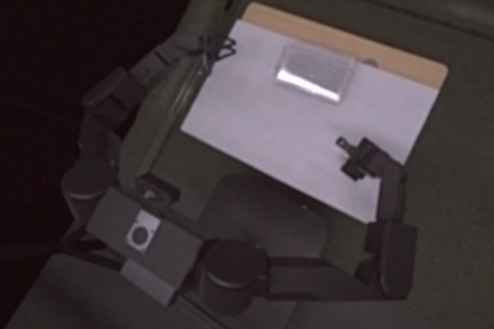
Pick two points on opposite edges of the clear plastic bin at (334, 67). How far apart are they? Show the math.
Real span ~ 17.1 cm
Edges: (304, 93), (320, 45)
Span in pixels = sqrt((320 - 304)**2 + (93 - 45)**2) = 51 px
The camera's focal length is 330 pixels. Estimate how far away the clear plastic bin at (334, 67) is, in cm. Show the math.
Depth = focal length * real span / span in pixels = 330 * 17.1 / 51 = 110.6 cm
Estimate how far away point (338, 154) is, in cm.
114.5
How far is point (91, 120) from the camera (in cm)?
96.1
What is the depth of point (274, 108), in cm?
122.7
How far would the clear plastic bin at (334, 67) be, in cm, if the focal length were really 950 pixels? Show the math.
Depth = focal length * real span / span in pixels = 950 * 17.1 / 51 = 318.5 cm
